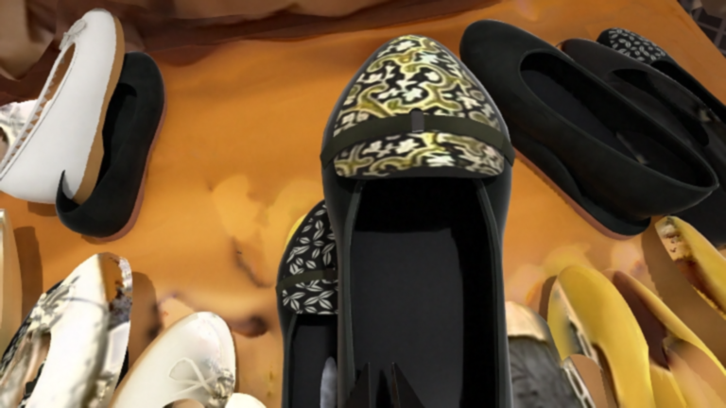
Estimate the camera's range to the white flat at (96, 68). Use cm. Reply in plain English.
Roughly 41.6 cm from the viewpoint.
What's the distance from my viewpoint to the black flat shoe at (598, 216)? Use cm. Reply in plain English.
The black flat shoe at (598, 216) sits about 39.2 cm away.
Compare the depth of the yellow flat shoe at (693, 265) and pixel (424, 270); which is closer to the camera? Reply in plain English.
Pixel (424, 270), I think.
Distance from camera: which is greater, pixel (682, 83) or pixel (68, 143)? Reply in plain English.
I think pixel (682, 83).
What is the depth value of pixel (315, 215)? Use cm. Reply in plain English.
That's 34.3 cm.
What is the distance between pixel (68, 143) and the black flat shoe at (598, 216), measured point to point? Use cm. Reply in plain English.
My estimate is 48.6 cm.
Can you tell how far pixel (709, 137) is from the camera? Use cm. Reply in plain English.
It's 39.8 cm away.
